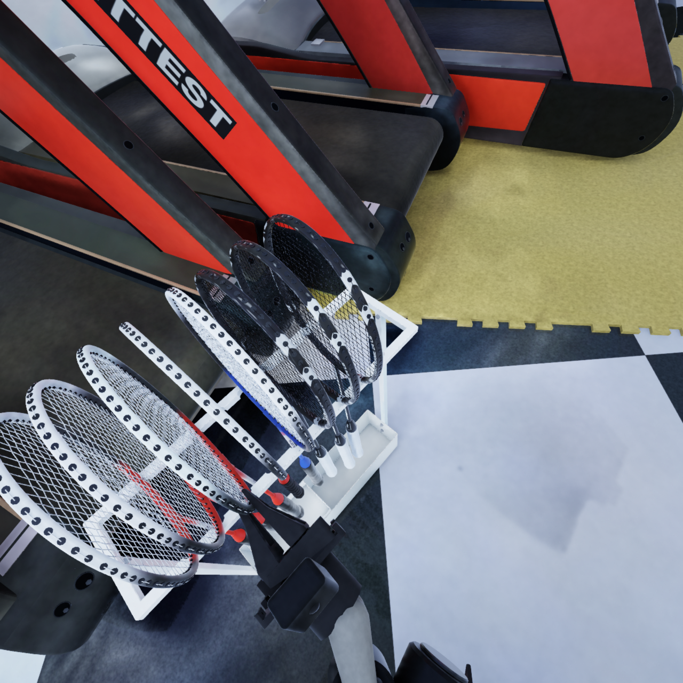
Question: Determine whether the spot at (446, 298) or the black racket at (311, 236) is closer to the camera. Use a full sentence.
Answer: Between the spot at (446, 298) and the black racket at (311, 236), the one closer to the camera is the black racket at (311, 236).

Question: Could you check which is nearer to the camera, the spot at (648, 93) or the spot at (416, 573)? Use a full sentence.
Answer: The nearer to the camera, of the spot at (648, 93) and the spot at (416, 573), is the spot at (416, 573).

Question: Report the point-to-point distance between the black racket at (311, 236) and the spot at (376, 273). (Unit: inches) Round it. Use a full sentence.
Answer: In the real scene, the black racket at (311, 236) and the spot at (376, 273) are separated by 31 inches, point to point.

